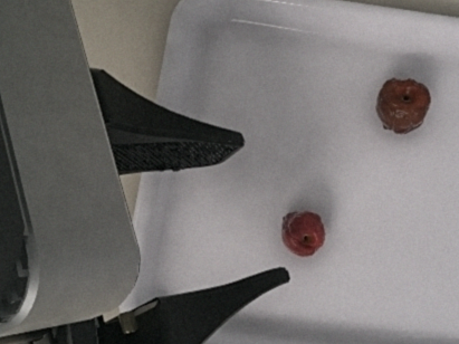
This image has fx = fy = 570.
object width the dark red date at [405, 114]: 2.7 centimetres
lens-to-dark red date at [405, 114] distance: 28.4 centimetres
